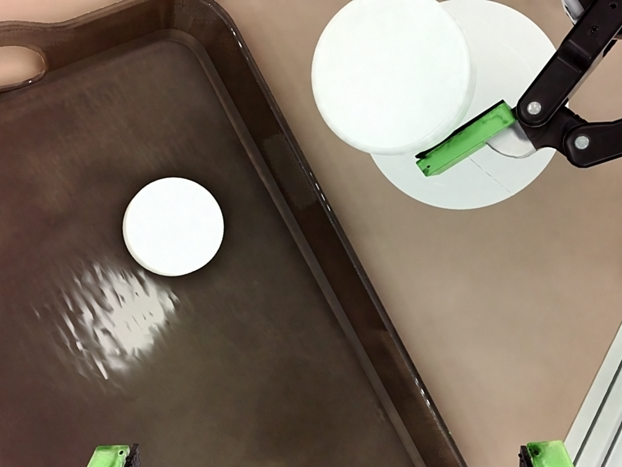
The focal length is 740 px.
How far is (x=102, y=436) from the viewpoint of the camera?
39.4 cm

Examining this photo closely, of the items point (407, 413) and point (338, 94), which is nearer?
point (338, 94)

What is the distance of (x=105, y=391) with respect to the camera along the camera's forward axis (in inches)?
15.66

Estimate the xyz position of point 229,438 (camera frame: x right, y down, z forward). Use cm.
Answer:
(-4.5, 11.4, 41.9)

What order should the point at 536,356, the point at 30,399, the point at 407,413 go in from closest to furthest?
the point at 30,399
the point at 407,413
the point at 536,356

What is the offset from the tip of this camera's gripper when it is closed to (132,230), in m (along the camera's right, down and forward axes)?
(-0.098, -0.050, 0.236)

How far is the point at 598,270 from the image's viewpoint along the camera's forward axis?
0.536 meters

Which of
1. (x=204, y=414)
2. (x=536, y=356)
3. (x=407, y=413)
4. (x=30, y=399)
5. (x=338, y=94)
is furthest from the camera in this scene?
(x=536, y=356)

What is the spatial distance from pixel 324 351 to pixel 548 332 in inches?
6.70

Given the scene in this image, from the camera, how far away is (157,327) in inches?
16.22

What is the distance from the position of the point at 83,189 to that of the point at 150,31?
0.326 ft

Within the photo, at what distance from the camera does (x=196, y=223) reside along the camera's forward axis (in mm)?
411

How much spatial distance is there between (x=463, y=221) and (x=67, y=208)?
0.253 meters

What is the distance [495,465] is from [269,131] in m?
0.261

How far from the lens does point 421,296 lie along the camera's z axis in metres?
0.481

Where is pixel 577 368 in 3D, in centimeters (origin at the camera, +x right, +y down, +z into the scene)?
(18.7, 9.4, 51.8)

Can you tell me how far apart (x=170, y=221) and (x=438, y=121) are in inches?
8.27

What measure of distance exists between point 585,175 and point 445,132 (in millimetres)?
343

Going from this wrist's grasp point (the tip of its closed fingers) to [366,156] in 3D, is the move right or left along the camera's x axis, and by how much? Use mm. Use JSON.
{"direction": "right", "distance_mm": 32}

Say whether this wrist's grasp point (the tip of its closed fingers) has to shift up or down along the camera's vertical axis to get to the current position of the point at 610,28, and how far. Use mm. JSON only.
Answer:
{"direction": "up", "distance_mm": 113}

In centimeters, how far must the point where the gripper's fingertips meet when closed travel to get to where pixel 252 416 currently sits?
27.0

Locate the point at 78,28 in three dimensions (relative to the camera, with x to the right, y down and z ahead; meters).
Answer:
(-0.123, -0.108, 0.398)

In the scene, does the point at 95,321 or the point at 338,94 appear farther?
the point at 95,321

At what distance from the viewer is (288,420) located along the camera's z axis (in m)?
0.433

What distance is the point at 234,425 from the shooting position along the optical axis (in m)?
0.421

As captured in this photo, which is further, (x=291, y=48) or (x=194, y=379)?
(x=291, y=48)

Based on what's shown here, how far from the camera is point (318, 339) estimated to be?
446 millimetres
